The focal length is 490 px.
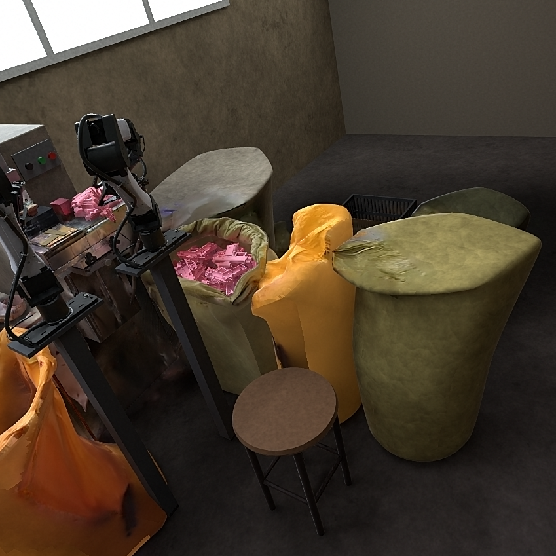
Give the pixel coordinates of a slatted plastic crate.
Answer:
[363,224]

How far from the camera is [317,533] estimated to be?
151.9 cm

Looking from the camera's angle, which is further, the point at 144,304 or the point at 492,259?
the point at 144,304

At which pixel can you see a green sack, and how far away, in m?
(415,342), 1.445 m

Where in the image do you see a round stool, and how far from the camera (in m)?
[277,426], 1.338 m

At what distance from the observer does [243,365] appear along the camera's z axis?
1875mm

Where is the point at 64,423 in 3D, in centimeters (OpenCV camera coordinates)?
(-61.4, 41.9, 142.9)

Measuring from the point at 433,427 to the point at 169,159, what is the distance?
2.113 meters

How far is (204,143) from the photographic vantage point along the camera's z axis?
3.095 meters

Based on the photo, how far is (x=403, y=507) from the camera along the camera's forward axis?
5.046 ft

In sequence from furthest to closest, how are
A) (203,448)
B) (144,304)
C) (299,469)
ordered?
(144,304) > (203,448) > (299,469)

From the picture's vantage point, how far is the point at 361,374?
1633 millimetres

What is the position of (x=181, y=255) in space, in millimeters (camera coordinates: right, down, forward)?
(-380, -90, 1945)

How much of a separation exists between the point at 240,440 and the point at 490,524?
2.619 ft

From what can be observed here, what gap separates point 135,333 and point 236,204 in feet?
2.332

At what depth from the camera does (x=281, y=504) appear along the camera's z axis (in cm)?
163.8

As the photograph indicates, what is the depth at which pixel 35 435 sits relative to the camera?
136.8 centimetres

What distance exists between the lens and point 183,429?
78.83 inches

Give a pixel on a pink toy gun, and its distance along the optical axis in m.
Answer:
[229,258], 1.804 m

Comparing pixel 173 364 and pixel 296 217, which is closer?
pixel 296 217

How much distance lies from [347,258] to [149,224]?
23.71 inches
